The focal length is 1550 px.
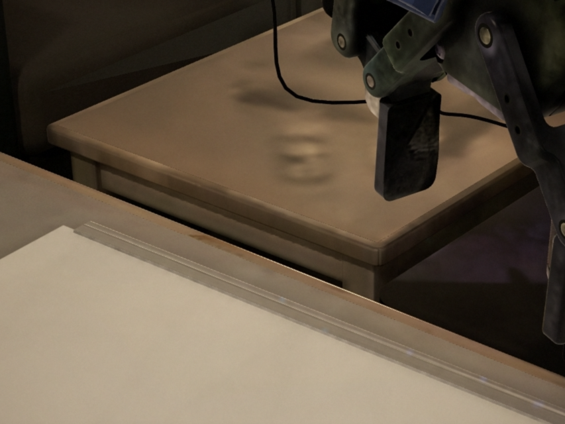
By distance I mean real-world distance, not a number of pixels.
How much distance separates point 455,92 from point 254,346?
3.967 feet

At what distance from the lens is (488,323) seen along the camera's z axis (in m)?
0.999

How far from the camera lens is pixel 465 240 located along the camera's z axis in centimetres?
110.1

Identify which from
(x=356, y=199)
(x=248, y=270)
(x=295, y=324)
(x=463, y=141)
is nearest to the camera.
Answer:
(x=295, y=324)

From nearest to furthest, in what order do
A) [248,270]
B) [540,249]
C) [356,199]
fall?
[248,270]
[540,249]
[356,199]

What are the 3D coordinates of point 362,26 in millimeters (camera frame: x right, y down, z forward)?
(27, -62, 516)

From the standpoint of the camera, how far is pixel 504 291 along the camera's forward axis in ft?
3.396

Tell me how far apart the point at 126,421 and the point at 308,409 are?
0.100 metres

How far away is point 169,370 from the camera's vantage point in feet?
2.941

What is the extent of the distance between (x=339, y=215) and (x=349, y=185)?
0.080m

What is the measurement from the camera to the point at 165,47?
94.96 inches

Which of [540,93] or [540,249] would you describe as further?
[540,249]

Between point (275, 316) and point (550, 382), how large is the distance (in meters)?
0.170

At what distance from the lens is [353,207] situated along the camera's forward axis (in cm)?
177.9

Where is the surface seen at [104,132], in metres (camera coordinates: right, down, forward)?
(-0.228, -0.101, 1.987)

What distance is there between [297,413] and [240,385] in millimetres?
43

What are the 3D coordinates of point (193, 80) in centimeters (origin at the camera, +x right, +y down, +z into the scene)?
(-12.2, -18.1, 213.6)

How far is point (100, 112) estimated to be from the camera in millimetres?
2044

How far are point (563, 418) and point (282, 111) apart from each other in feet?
4.032

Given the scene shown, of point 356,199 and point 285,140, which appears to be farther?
point 285,140

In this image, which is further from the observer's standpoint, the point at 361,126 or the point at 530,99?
the point at 361,126

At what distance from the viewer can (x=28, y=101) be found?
7.333 ft

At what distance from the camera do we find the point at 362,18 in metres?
0.526
